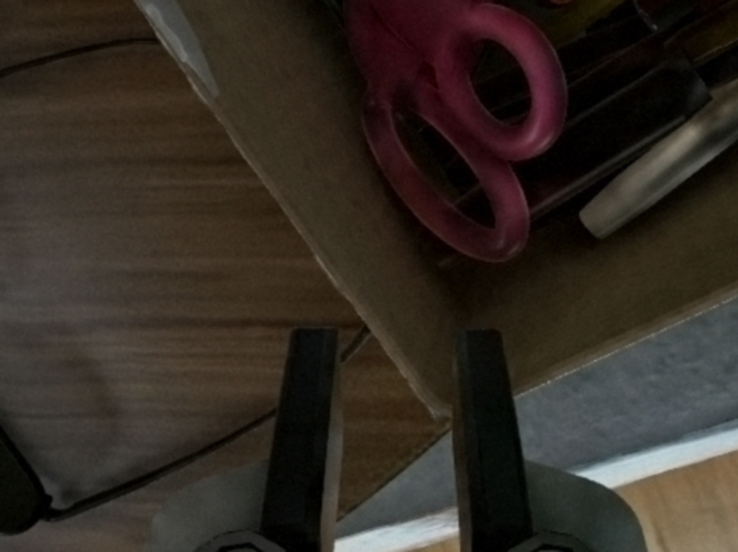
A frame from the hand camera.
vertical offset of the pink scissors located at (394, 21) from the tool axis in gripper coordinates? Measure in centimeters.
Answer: The gripper should go 3 centimeters up.
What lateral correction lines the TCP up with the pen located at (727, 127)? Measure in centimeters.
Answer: Looks like 6 centimeters to the right.
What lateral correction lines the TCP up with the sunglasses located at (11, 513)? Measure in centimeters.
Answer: Looks like 12 centimeters to the left.
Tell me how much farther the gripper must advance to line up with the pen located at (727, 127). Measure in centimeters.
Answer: Still 6 centimeters.
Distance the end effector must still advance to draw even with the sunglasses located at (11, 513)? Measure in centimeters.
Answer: Roughly 11 centimeters ahead of the tips.
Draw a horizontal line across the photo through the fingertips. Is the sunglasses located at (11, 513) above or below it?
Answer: The sunglasses located at (11, 513) appears below the fingertips in the photo.
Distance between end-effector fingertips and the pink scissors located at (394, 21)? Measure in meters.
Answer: It measures 0.09 meters.
